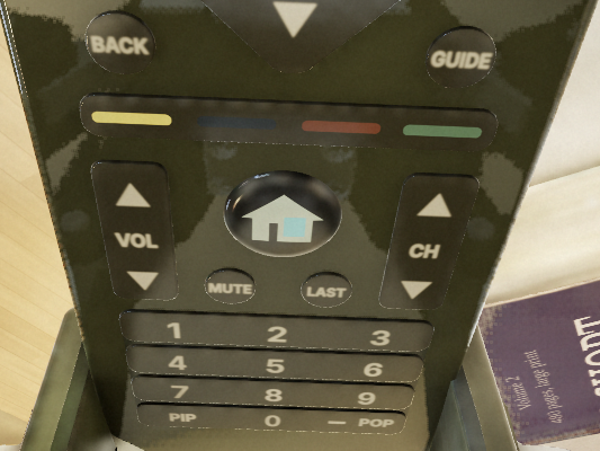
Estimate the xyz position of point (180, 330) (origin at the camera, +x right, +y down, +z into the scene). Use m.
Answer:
(-0.016, 0.014, 0.097)

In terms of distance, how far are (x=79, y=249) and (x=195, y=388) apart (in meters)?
0.03

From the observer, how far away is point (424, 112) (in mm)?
72

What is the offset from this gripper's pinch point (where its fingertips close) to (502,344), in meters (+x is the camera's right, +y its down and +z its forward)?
(0.057, 0.013, 0.059)

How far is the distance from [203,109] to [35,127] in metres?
0.02

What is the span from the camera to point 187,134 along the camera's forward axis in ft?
0.24

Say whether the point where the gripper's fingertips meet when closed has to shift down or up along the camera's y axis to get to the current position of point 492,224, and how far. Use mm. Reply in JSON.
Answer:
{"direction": "up", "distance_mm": 18}

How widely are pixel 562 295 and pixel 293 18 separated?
4.96 inches

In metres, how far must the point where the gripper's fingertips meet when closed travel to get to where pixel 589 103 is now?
0.09

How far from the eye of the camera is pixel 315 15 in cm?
6.5

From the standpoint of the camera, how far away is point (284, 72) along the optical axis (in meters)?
0.07

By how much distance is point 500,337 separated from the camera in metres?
0.18

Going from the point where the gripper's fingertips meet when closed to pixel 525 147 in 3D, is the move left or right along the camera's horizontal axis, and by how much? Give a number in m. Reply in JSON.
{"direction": "right", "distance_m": 0.028}

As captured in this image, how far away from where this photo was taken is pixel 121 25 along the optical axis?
65 mm

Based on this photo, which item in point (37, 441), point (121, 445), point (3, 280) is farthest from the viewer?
point (3, 280)

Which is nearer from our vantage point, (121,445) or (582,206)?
(121,445)

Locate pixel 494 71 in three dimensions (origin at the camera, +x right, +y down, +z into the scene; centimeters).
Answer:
(1.9, -1.5, 7.0)

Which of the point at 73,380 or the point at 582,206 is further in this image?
the point at 582,206

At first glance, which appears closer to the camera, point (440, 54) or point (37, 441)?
point (440, 54)

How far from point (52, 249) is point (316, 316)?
1.18 meters

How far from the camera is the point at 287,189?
7.9 centimetres

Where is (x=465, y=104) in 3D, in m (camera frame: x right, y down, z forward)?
(0.016, -0.012, 0.072)

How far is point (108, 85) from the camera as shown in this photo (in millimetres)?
70

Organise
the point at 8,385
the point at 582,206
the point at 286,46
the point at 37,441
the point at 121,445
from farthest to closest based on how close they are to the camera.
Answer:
the point at 8,385
the point at 582,206
the point at 121,445
the point at 37,441
the point at 286,46

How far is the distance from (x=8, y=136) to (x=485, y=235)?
101.8 centimetres

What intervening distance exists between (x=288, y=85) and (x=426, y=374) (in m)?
0.05

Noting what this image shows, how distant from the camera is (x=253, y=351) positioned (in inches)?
3.96
